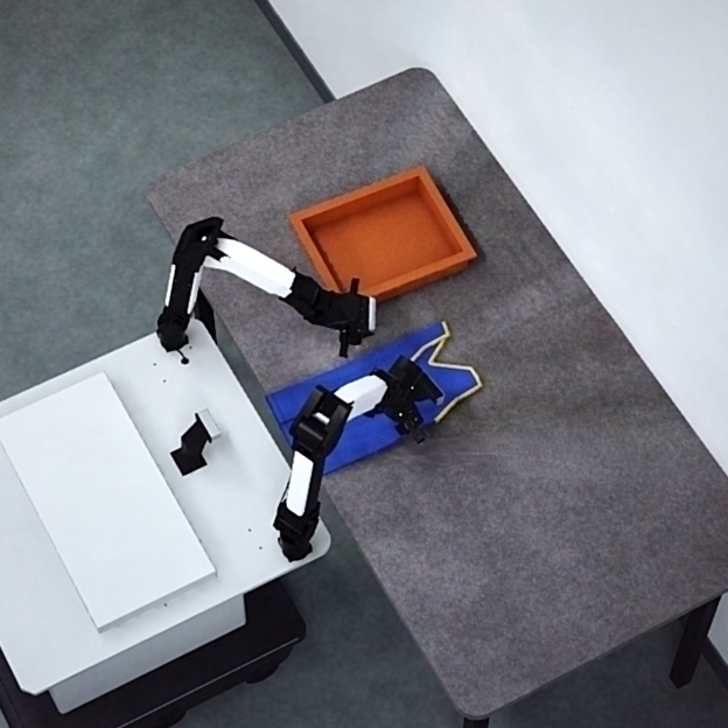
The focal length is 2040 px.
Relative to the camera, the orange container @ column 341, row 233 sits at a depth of 16 ft.
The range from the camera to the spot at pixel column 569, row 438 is 15 ft.
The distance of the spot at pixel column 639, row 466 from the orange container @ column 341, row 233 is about 3 ft.
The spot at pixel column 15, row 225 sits 19 ft from the camera.
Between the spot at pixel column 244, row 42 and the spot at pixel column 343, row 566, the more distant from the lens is the spot at pixel column 244, row 42.
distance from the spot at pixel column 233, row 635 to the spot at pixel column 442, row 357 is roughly 3 ft
